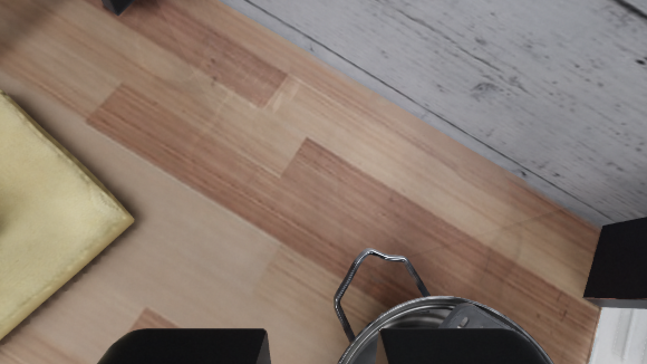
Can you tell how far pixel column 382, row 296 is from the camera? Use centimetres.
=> Close to 19.6 centimetres.
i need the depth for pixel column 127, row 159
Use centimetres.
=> 19.6 centimetres or so.
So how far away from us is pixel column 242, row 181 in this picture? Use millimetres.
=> Estimated at 202 millimetres.
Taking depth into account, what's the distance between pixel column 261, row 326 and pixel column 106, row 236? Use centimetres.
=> 8.4 centimetres or so.
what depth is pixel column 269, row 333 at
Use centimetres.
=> 18.2 centimetres from the camera.
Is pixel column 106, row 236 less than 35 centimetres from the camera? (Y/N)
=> Y
